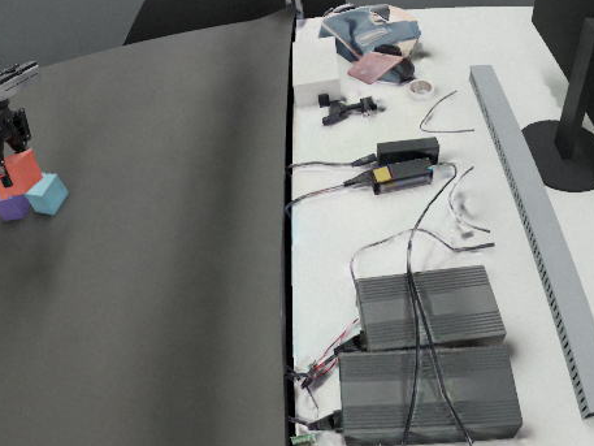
Input: In this picture, how far from the camera is pixel (348, 86)? Use mm.
Output: 1184 mm.
Input: Between pixel (311, 324) and the bag at (399, 35), how far is it? Use mm.
Output: 736 mm.
Input: So is the bag at (399, 35) further from the camera than 690 mm, would you say? (yes/no)
Output: Yes.
Input: how far between the white box at (308, 69) and the power supply at (450, 325)
Use mm.
Output: 662 mm.
Input: Relative to the camera, is the adapter at (404, 148) nearer than the red block at (17, 169)? (yes/no)
Output: No.
